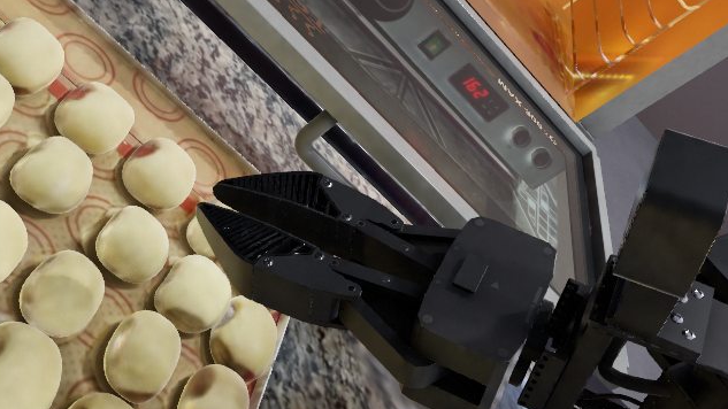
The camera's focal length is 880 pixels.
**Depth reading at point x=556, y=98? In millimetres, please.**
1036 mm.

**Depth reading at point x=424, y=291? In millimetres, please.**
407 mm.

**Depth reading at point x=250, y=280? In millimetres, please.**
414 mm.

